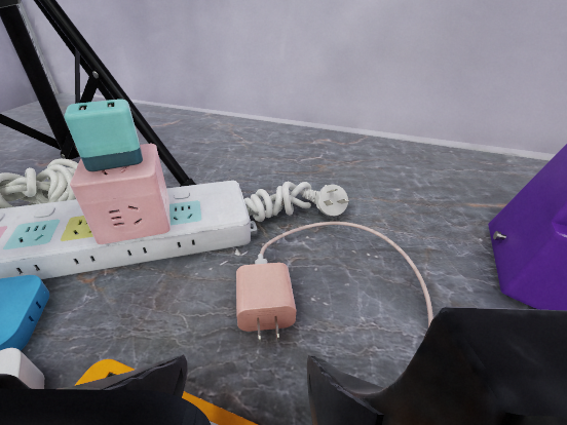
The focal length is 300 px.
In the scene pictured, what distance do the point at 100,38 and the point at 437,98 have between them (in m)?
0.655

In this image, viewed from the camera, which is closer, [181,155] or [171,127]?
[181,155]

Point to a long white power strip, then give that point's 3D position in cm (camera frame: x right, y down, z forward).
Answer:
(40, 241), at (-20.5, 2.5, 24.9)

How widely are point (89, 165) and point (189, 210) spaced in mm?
93

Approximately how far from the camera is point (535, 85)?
1.478ft

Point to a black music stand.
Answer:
(91, 64)

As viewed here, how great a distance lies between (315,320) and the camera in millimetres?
234

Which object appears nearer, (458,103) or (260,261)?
(260,261)

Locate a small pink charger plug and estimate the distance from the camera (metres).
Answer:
[269,294], 0.219 metres

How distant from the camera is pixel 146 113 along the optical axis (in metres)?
0.580

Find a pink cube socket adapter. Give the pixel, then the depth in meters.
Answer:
[119, 204], 0.231 meters

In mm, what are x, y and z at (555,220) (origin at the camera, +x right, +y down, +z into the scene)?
(202, 6, 232)

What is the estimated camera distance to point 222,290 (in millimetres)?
254

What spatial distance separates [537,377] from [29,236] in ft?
1.083

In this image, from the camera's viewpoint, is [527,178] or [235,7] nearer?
[527,178]

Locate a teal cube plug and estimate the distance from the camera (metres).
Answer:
[97,142], 0.213 metres

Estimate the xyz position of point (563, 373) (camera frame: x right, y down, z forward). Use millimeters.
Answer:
(27, 15, 30)

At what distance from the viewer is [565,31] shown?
0.408 meters

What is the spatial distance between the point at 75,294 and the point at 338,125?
0.481 meters

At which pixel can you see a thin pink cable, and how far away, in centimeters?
[324,223], 29.4 centimeters

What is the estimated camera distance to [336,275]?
0.888 feet

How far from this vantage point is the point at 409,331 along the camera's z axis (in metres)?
0.230

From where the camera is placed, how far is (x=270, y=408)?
0.185 meters
